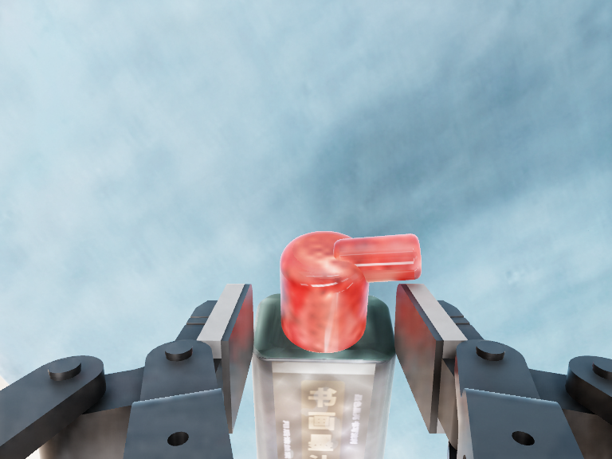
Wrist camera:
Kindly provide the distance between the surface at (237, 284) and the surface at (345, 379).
They're about 1.7 in apart.

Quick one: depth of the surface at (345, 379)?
It's roughly 5.1 in from the lens.

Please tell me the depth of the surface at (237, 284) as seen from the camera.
Estimated at 4.7 in.

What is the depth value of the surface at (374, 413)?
It's roughly 5.4 in from the lens.

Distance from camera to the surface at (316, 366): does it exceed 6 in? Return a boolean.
false

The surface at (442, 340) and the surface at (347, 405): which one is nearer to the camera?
Should be the surface at (442, 340).

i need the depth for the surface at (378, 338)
That's 5.2 in.

